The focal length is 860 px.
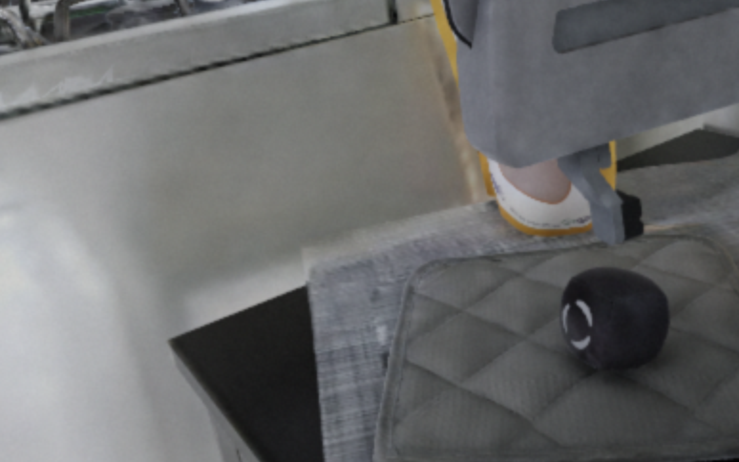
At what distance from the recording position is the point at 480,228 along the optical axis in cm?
63.5

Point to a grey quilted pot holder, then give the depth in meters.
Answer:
[442, 403], 0.427 meters

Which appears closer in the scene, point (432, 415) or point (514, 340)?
point (432, 415)

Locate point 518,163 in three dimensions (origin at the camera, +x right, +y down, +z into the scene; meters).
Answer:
(0.056, -0.025, 0.315)

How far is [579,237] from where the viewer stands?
59.1cm

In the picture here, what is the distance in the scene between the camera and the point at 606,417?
0.393 metres

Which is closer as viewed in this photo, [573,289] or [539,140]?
[539,140]

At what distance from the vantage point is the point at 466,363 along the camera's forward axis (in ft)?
1.492

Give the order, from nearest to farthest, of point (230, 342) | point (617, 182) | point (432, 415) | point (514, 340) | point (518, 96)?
point (518, 96) < point (432, 415) < point (514, 340) < point (230, 342) < point (617, 182)

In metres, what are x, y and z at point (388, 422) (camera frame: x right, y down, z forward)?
(0.010, 0.094, 0.424)

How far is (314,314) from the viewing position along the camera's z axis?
1.829 ft

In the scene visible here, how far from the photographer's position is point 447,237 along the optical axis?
63.0 centimetres

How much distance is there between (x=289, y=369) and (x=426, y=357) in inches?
3.37

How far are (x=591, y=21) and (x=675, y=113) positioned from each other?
0.172 ft

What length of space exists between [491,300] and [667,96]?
21.2cm

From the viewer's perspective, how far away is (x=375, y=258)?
2.028ft

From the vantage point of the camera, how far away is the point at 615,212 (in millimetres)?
341

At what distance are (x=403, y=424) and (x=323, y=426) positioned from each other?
48mm
